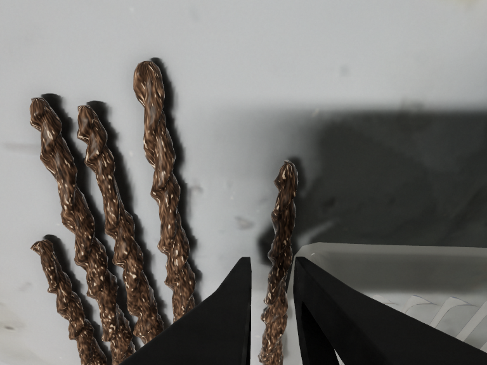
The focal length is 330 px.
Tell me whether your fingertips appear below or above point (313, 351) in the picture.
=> above
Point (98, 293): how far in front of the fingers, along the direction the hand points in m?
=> 0.006
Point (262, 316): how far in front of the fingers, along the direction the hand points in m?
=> 0.013
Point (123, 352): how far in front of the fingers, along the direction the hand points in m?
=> 0.014
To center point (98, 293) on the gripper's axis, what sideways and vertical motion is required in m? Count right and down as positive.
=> -0.062, +0.013
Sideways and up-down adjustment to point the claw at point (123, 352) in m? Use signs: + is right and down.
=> -0.060, +0.050
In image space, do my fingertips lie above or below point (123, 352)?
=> above
